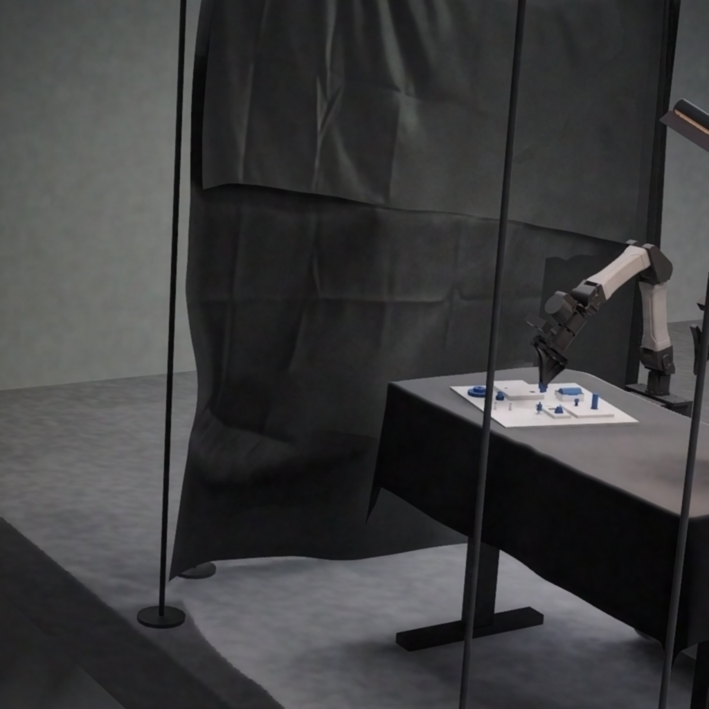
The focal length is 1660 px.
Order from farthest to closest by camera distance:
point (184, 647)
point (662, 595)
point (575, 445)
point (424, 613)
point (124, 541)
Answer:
1. point (124, 541)
2. point (424, 613)
3. point (184, 647)
4. point (575, 445)
5. point (662, 595)

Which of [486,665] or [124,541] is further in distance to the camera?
[124,541]

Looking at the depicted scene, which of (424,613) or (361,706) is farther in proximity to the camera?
(424,613)

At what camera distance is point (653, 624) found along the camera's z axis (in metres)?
3.745

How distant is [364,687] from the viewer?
4.445 m

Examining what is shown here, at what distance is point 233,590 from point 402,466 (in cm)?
79.9

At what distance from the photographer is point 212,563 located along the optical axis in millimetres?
5206

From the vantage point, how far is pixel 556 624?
16.190 ft

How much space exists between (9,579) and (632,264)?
2.083 metres

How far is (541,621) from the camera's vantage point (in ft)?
16.158

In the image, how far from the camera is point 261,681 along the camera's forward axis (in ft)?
14.563

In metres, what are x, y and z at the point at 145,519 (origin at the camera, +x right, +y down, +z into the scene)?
(-0.703, 0.555, 5.589)

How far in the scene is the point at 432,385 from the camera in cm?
462.2

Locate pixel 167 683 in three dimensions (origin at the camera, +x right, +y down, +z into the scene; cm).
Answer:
(-49.3, 86.8, 439.6)

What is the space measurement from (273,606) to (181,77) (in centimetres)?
158.6

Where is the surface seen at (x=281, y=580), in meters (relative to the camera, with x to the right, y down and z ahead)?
(-0.226, 0.698, 5.139)

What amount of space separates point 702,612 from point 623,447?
564mm

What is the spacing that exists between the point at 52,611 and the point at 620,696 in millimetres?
1630

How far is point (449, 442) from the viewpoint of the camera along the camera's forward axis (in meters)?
4.378

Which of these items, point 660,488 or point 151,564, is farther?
point 151,564

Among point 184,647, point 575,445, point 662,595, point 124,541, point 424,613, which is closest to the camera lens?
point 662,595

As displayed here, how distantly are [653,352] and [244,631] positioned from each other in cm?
139.9

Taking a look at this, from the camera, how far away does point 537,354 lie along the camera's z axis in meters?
4.387
